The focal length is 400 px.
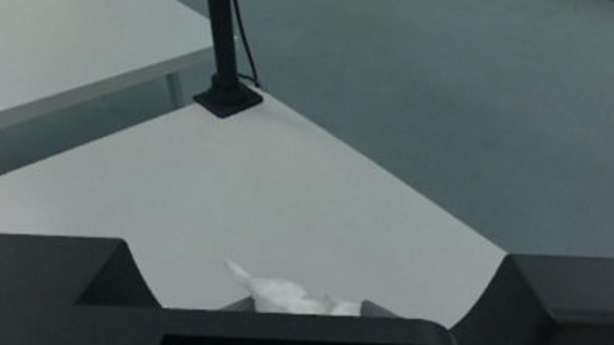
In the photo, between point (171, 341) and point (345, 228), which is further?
point (345, 228)

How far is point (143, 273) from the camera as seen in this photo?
345mm

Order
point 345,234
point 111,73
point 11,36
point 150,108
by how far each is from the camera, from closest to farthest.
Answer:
point 345,234 → point 111,73 → point 11,36 → point 150,108

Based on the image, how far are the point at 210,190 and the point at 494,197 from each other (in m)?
1.332

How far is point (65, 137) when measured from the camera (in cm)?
166.4

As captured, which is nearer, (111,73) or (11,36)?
(111,73)

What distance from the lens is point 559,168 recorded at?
1614 mm

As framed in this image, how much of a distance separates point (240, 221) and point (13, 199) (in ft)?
0.765

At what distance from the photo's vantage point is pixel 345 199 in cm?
41.7

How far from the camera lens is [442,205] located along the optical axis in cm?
144.3

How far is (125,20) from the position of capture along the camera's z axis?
0.736 meters

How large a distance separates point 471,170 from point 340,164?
4.242 feet

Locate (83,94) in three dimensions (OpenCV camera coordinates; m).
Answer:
(-0.321, -0.112, 0.574)

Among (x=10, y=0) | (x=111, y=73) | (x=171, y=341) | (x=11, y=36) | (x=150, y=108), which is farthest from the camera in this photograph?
(x=150, y=108)

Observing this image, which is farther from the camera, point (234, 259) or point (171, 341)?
point (234, 259)

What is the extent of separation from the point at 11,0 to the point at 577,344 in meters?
1.033

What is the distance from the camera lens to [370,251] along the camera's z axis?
369mm

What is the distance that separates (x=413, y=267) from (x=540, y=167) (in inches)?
60.27

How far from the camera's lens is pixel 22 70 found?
0.593m

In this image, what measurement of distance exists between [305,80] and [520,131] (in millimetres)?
1059

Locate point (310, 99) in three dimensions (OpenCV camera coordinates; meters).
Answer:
(0.017, -0.358, 1.940)

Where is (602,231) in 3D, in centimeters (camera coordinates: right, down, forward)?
(102.8, 20.6, 137.4)

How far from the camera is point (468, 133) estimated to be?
5.821ft
